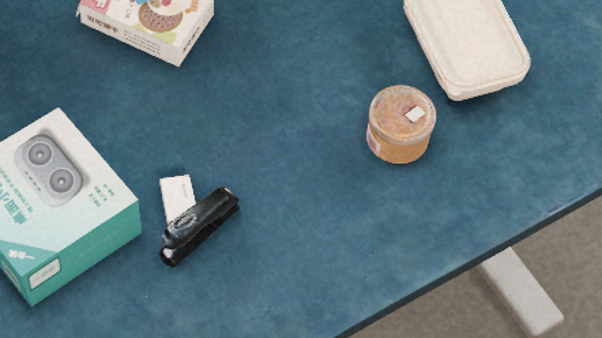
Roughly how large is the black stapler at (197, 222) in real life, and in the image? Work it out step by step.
Real size ~ 11.7 cm
Endpoints: (159, 256), (231, 192)
Apparent size = sqrt((231 - 159)**2 + (256 - 192)**2) = 96 px
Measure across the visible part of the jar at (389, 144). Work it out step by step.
Real size ~ 7.6 cm
Endpoints: (366, 139), (423, 152)
Apparent size = sqrt((423 - 366)**2 + (152 - 139)**2) = 58 px
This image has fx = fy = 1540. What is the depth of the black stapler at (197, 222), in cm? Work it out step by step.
Distance from the camera = focal length * real size / apparent size = 1540 * 11.7 / 96 = 187.7 cm
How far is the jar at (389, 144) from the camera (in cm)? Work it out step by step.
Distance from the camera = focal length * real size / apparent size = 1540 * 7.6 / 58 = 201.8 cm
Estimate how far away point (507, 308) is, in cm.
269.0
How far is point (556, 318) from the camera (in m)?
2.663
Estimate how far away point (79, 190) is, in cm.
183.7
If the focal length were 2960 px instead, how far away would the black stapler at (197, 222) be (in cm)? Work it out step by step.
Distance from the camera = focal length * real size / apparent size = 2960 * 11.7 / 96 = 360.8 cm
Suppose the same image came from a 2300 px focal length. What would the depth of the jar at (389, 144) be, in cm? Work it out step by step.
Distance from the camera = focal length * real size / apparent size = 2300 * 7.6 / 58 = 301.4 cm
